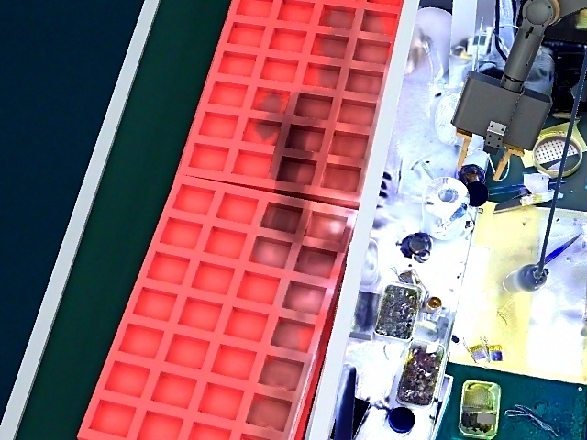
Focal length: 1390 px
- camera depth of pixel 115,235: 8.1 ft
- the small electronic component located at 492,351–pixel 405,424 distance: 0.8 ft
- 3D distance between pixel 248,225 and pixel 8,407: 1.6 ft
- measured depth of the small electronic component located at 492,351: 7.5 ft
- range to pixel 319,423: 4.1 ft
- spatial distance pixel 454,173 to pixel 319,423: 3.9 ft
